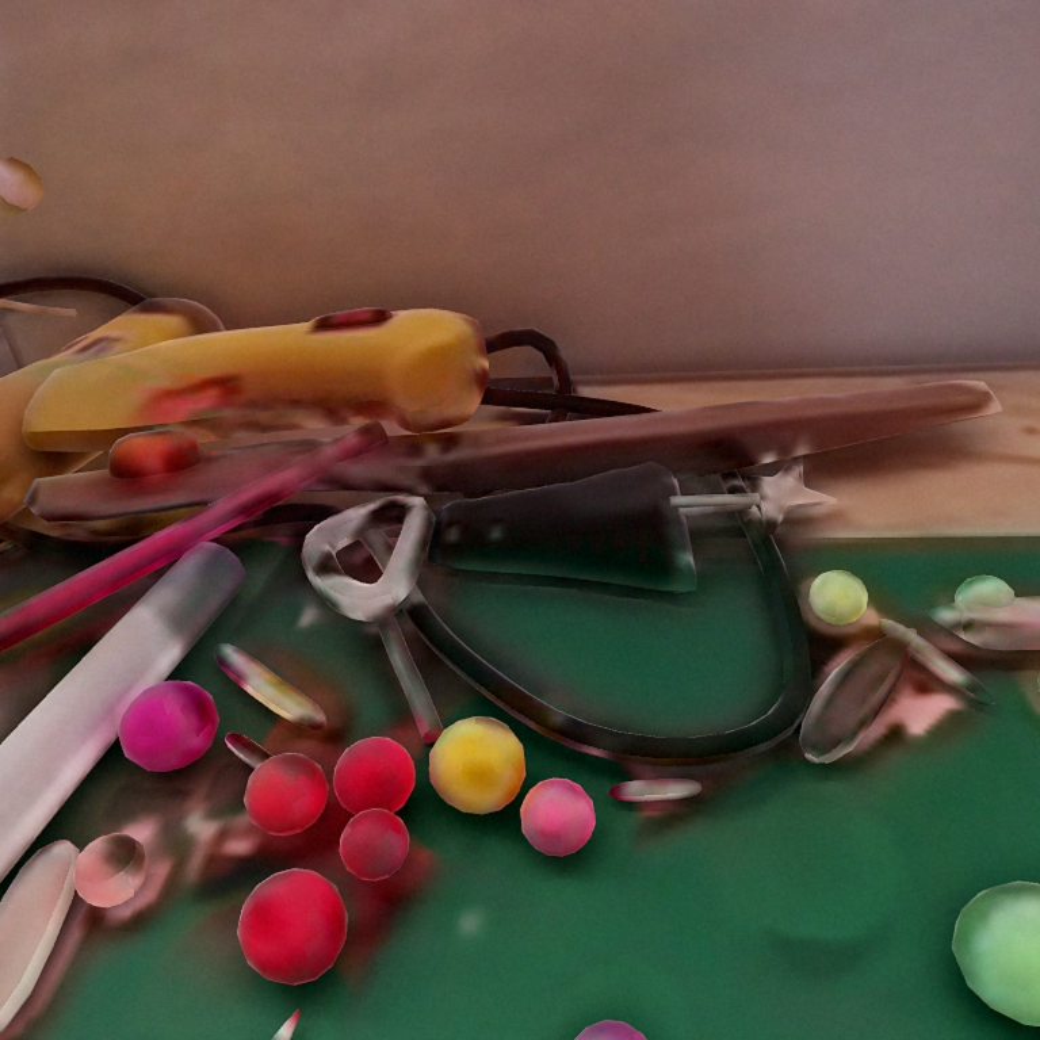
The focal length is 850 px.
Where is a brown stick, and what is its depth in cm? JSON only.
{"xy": [428, 461], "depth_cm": 16.2}
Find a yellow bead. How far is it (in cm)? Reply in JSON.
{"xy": [466, 760], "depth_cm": 10.4}
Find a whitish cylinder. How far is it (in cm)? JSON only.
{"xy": [165, 612], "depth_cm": 13.2}
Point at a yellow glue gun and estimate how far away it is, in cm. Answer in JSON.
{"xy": [295, 377], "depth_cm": 16.5}
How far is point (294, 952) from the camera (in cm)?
8.7
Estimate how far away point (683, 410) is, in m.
0.18
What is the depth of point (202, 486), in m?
0.15
